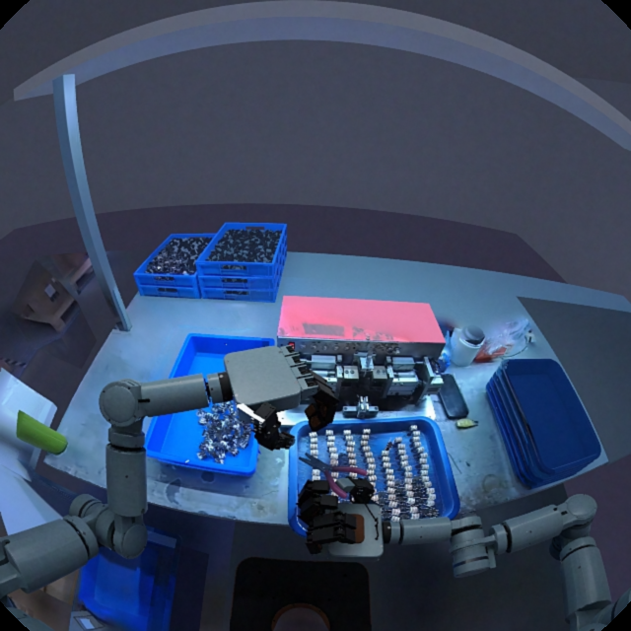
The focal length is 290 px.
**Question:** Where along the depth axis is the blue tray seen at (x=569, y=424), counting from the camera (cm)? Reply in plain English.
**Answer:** Depth: 63.6 cm.

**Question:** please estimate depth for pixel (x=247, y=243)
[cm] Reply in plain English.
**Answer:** 126.2 cm.

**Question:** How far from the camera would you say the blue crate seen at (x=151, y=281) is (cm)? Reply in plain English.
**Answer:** I'd estimate 111.9 cm.

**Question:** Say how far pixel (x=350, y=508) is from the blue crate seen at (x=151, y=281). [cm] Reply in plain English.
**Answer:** 113.5 cm

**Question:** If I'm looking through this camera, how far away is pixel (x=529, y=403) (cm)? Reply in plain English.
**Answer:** Close to 71.0 cm.

